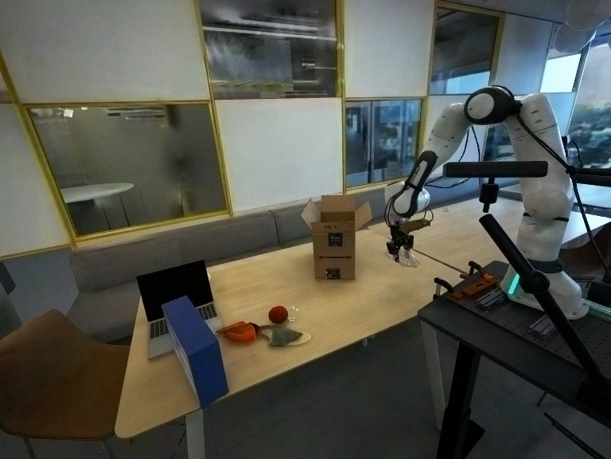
Query: Do you think the red ball at pixel [276, 315] or the brown carton box at pixel [328, 229] is closer to the camera?
Result: The red ball is nearer.
Query: If I'm looking through this camera, how far away is the clear air pillow at pixel [407, 258]?
Result: Depth: 118.6 centimetres.
Query: How far apart are the brown carton box at pixel [328, 229] and the spot at [379, 277] in real space, point to point?
Result: That's roughly 38.5 centimetres.
Query: camera to the blue package at pixel [197, 362] distance pls
Result: About 73.8 centimetres.
Query: In this picture, how far from the camera is the spot at [479, 168]?
Result: 51.9 centimetres.
Query: Say how far the red ball at pixel [276, 315] is from the clear air pillow at pixel [407, 258].
Result: Roughly 60.9 centimetres in a straight line.
Query: From the camera's point of view, is the spot at [379, 277] or the spot at [261, 327] farther away?
Result: The spot at [379, 277] sits farther back.
